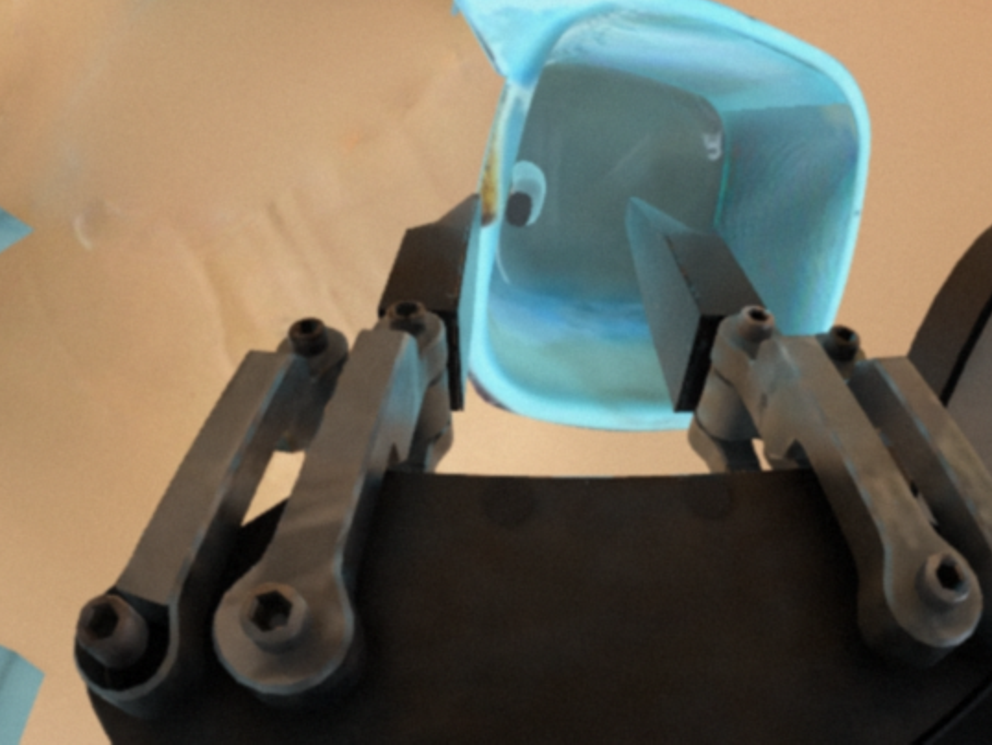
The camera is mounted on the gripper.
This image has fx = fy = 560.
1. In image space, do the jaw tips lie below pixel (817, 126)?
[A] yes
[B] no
A
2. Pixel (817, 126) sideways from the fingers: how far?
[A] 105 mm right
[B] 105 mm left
A
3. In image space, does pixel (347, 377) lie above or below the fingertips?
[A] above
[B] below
B
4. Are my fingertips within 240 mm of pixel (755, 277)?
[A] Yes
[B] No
A
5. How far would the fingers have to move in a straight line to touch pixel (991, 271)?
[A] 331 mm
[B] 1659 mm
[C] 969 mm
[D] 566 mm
A
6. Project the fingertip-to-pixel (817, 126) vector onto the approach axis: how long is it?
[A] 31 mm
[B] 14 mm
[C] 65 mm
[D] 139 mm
C
